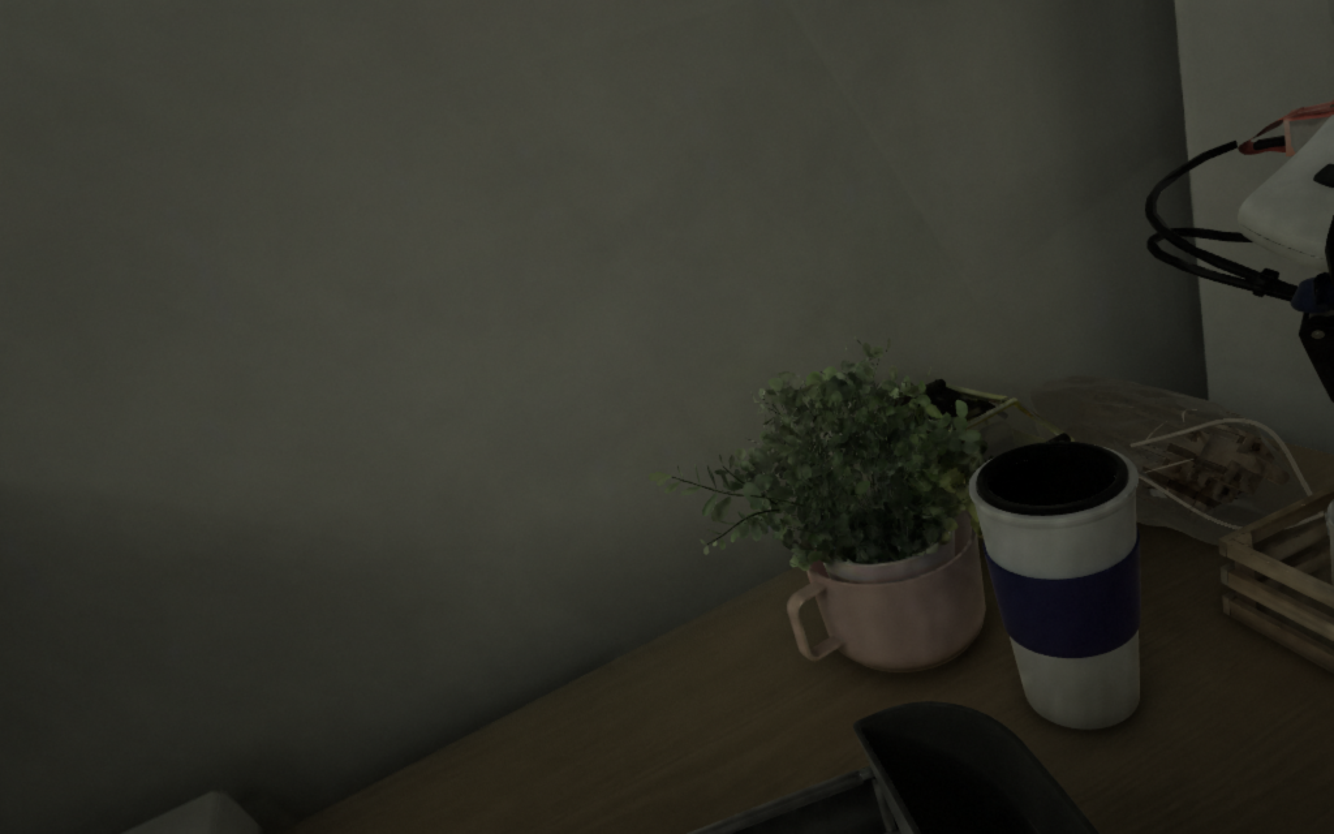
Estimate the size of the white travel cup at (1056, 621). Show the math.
Actual size ~ 17.4 cm
Edge pixels: (1052, 441), (1059, 724)
Size in the image = sqrt((1059 - 1052)**2 + (724 - 441)**2) = 283 px
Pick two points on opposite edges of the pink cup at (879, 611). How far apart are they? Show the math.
Actual size ~ 13.7 cm
Edge pixels: (796, 640), (982, 577)
Size in the image = sqrt((982 - 796)**2 + (640 - 577)**2) = 196 px
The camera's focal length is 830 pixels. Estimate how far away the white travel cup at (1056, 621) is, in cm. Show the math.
Distance from the camera = focal length * actual size / size in the image = 830 * 17.4 / 283 = 51.0 cm
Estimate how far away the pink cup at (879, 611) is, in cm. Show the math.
Distance from the camera = focal length * actual size / size in the image = 830 * 13.7 / 196 = 58.0 cm
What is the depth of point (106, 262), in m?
0.54
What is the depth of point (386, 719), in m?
0.69
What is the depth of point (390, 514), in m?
0.65
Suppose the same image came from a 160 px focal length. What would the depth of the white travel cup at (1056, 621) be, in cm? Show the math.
Distance from the camera = focal length * actual size / size in the image = 160 * 17.4 / 283 = 9.8 cm
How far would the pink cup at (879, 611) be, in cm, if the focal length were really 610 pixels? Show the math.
Distance from the camera = focal length * actual size / size in the image = 610 * 13.7 / 196 = 42.6 cm
